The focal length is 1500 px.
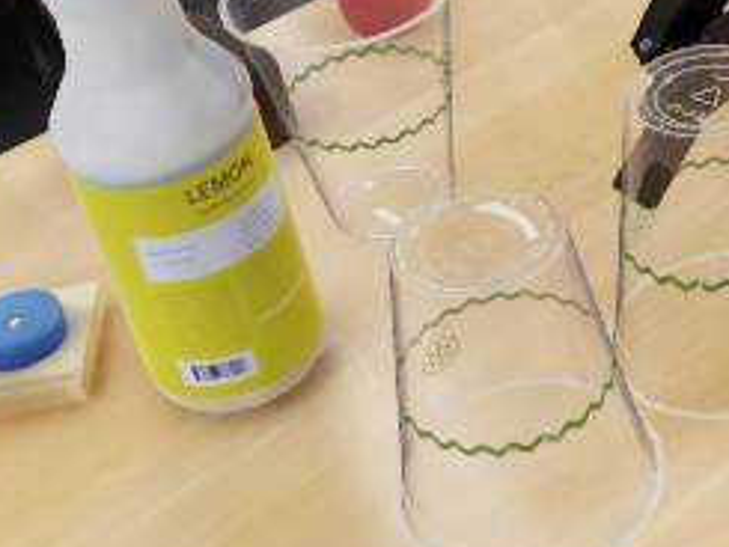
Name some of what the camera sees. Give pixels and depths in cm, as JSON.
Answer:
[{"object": "blue disc", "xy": [40, 325], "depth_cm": 60.8}, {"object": "clear cup", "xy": [709, 191], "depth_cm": 46.8}, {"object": "spray bottle", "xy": [218, 224], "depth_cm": 52.2}]

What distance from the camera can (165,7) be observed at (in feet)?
1.617

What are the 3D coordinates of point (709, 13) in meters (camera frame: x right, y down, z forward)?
(0.127, -0.097, 0.543)

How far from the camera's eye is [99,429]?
58.8 cm

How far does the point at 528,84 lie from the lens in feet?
2.320

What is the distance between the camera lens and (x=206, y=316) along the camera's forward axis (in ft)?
1.779

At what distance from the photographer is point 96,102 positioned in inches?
19.69

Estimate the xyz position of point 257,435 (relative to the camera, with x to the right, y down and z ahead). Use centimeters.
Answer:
(-3.8, 5.9, 56.6)

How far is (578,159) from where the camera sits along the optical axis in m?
0.654

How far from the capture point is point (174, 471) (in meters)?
0.562

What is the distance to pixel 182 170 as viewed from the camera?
1.659ft

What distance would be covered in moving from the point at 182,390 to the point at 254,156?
0.099m
